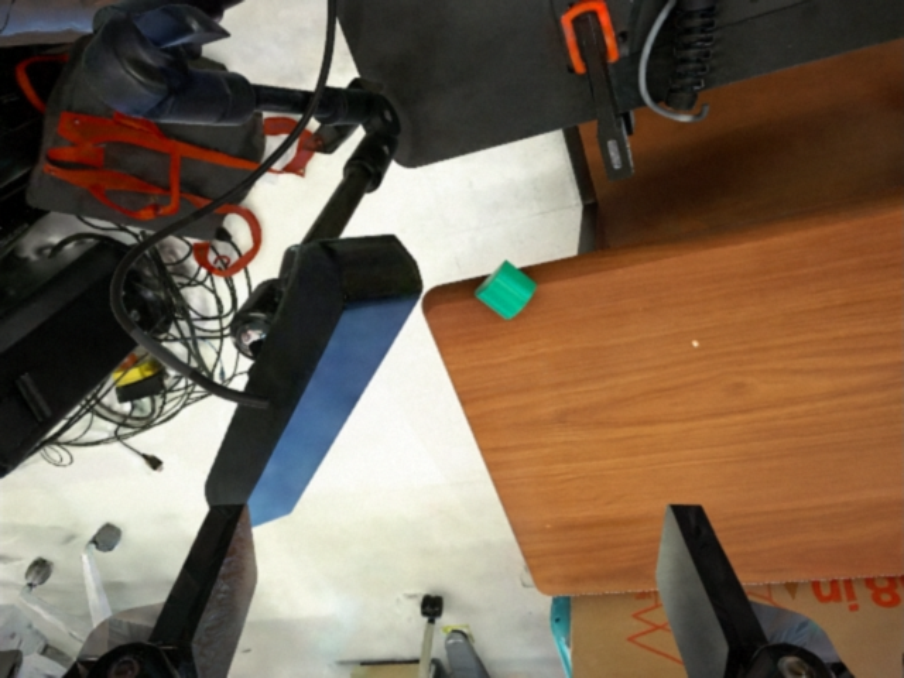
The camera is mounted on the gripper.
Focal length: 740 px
**Question:** What left-right and up-down translation of the end effector aligns it with the coiled grey cable at pixel x=671, y=3, leaving depth alone (cm)? No need to be exact. Format: JSON Positive means right and up.
**Answer:** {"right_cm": 13, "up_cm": 9}

**Question:** Determine whether point x=551, y=315 is within 55 cm of the end-effector fingertips. Format: JSON
**Answer:** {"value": true}

**Question:** How far is point x=798, y=317 displaced sideways from the gripper fingers (cm)? No need to be exact. Format: JSON Positive means right.
**Answer:** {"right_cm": 24}

**Question:** whats the distance to point x=771, y=256 from the gripper fingers
I need it in cm. No need to be exact. Format: JSON
**Answer:** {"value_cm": 39}

**Question:** Please report the distance between the lens and the coiled grey cable at pixel x=671, y=3. I need it in cm. No need to be exact. Format: JSON
**Answer:** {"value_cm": 43}

**Question:** How far forward, along the gripper's axis, is point x=798, y=317 from the tips of the jaws (cm)? No need to be exact. Format: JSON
**Answer:** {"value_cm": 33}

